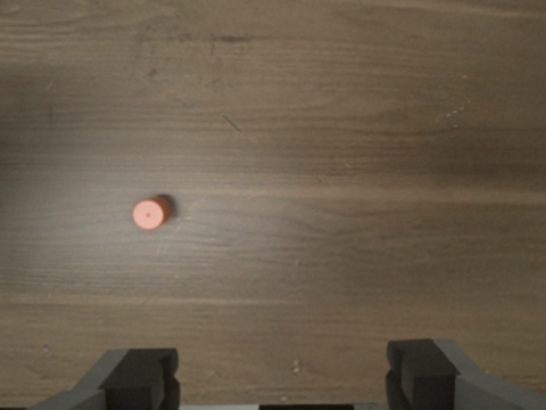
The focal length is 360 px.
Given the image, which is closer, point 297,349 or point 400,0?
point 400,0

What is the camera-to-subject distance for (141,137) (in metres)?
0.332

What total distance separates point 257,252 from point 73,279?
17.2 centimetres

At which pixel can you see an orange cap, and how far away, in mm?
(162,212), 317 mm

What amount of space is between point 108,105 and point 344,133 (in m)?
0.211

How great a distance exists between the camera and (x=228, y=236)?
0.343 meters

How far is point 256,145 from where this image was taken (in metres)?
0.332

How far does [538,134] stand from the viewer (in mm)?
329

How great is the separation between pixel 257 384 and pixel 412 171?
0.260 metres

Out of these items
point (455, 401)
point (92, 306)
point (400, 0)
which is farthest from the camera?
point (92, 306)

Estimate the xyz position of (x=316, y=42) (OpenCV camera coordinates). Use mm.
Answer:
(40, -145, 320)

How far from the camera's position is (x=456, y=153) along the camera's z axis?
332 millimetres

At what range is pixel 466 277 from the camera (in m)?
0.348

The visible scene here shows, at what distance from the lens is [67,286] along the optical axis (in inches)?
13.78

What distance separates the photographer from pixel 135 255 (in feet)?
1.135

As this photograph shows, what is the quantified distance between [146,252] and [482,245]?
1.073ft

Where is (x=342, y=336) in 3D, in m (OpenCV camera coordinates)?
(0.071, 0.132, 0.356)

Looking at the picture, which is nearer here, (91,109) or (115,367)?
(115,367)
